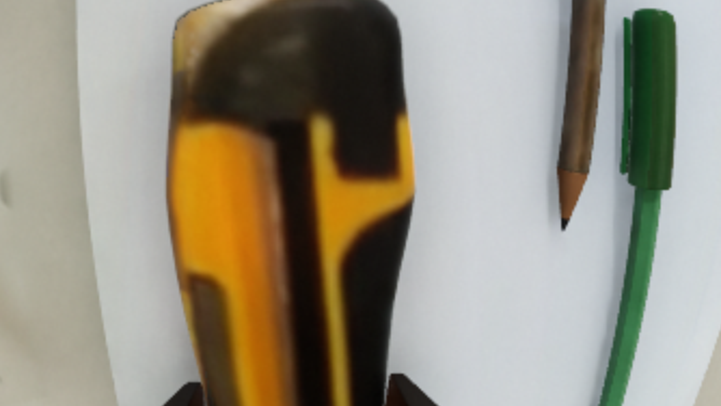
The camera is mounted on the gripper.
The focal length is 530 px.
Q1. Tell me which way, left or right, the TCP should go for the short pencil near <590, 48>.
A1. Right for the short pencil near <590, 48>.

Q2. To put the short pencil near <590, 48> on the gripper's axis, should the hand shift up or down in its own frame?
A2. It's up in the gripper's frame.

